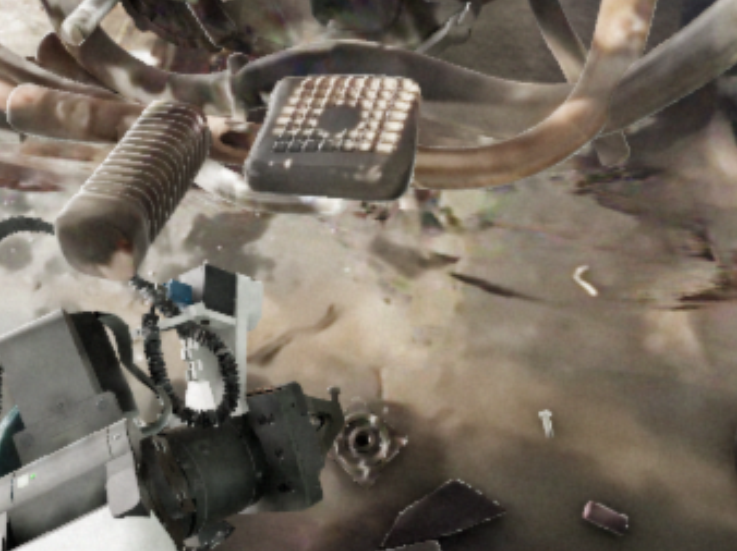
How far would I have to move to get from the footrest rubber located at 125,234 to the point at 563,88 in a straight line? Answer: It's about 25.6 cm.
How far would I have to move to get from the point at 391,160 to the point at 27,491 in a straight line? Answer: It's about 18.5 cm.
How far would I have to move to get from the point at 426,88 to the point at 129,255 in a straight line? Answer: It's about 20.6 cm.
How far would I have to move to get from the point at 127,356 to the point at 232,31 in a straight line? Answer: It's about 20.8 cm.
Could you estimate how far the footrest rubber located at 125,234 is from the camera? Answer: Estimated at 28.4 cm.
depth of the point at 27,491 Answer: Its depth is about 26.0 cm.
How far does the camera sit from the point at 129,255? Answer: It's about 29.2 cm away.
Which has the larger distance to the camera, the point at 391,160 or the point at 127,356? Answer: The point at 127,356.
